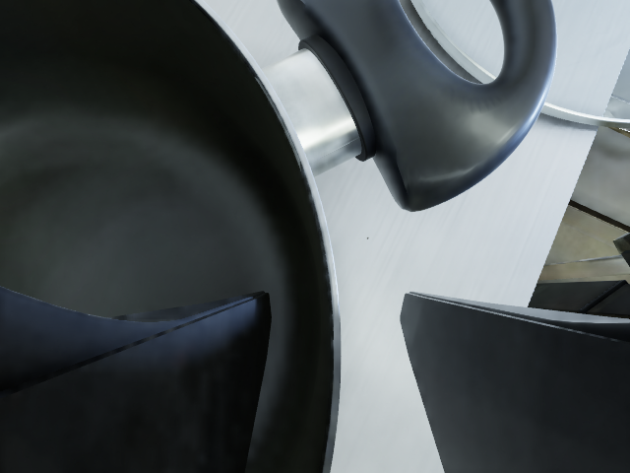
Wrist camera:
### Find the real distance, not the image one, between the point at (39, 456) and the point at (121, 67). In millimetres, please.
Around 186 mm.

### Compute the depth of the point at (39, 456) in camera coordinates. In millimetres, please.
Around 21 mm.

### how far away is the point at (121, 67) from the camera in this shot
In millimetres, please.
Around 166 mm.

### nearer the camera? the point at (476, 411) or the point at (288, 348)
The point at (476, 411).

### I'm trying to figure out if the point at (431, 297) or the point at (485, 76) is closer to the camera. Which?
The point at (431, 297).

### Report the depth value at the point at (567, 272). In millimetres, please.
Around 368 mm.

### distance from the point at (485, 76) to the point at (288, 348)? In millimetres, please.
Around 175 mm.

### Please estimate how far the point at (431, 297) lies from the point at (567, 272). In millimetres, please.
Around 367 mm.

